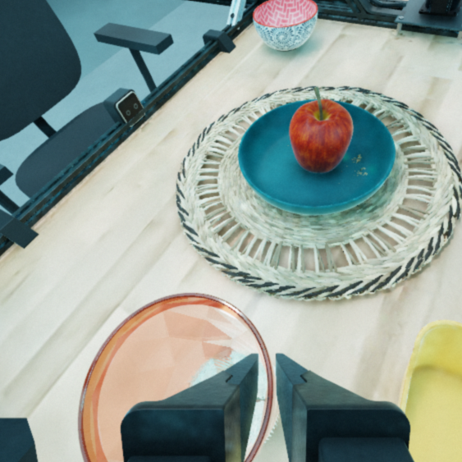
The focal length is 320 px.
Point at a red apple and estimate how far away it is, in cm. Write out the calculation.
Position in the image: (327, 127)
Edges: (297, 163), (341, 106)
Apparent span = √((341 - 297)² + (163 - 106)²) = 72 px
Physical span ≈ 8.2 cm
Depth = focal length × physical span / apparent span = 320 × 8.2 / 72 = 36.4 cm
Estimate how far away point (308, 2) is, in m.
0.599
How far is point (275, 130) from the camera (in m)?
0.462
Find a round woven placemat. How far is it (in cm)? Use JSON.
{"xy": [311, 285], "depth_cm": 33.9}
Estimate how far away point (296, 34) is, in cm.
56.2
